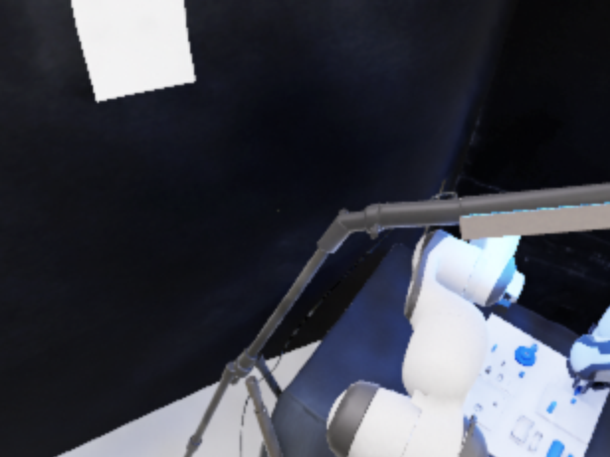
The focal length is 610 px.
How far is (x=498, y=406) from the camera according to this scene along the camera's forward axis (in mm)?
1540

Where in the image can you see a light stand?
(549, 210)

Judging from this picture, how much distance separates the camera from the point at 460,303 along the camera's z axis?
897 mm

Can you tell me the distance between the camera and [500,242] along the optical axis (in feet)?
3.519

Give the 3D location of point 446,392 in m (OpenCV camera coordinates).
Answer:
(0.184, 0.214, 0.784)

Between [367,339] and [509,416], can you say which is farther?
[367,339]

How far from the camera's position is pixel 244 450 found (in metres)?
2.237

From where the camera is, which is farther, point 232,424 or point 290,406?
point 232,424

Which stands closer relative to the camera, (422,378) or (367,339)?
(422,378)

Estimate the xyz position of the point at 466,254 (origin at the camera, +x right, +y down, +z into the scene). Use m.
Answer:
(0.290, 0.049, 1.074)

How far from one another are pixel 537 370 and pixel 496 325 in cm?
17.3

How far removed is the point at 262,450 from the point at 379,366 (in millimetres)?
345

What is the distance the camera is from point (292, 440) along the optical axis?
152.8 cm

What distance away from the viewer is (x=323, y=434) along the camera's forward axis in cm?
150.3

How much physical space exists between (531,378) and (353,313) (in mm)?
522

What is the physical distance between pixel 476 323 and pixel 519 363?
34.62 inches

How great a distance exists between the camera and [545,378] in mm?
1610

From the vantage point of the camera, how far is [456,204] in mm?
1016
